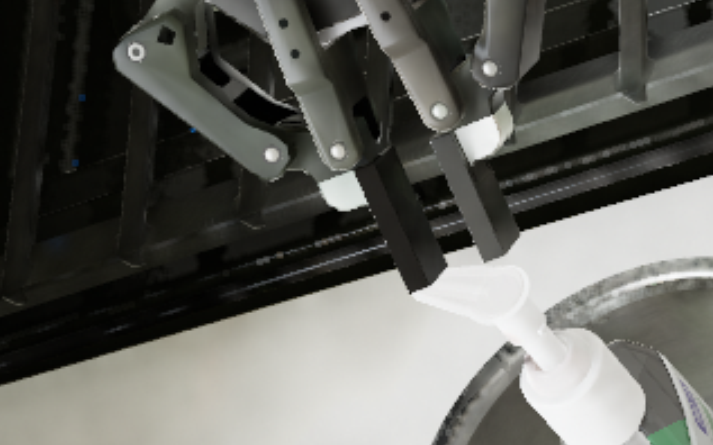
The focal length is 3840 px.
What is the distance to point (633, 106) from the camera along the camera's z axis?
1.323m

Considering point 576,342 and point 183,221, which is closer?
point 576,342

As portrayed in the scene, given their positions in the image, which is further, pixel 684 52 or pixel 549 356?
pixel 684 52

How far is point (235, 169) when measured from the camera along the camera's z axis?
4.719ft

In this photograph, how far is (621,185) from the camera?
1.361 meters

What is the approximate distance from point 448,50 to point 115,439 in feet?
1.235

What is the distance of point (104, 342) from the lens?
56.86 inches

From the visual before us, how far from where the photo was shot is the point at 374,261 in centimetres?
140.0

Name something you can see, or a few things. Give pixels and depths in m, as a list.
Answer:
- stove grate (142, 234): 1.399 m

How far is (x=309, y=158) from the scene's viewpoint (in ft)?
3.496

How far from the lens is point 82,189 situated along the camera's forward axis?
149.1 centimetres

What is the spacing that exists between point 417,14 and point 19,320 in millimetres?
441

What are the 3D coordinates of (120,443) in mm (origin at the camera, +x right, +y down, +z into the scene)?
(-85, 80, 1388)

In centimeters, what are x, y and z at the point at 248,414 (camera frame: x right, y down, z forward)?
(-3.8, 6.8, 136.4)

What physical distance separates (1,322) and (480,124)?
44.2 centimetres

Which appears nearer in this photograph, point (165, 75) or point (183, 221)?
point (165, 75)

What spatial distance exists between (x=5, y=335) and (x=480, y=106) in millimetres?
439

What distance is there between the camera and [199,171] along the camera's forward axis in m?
1.448
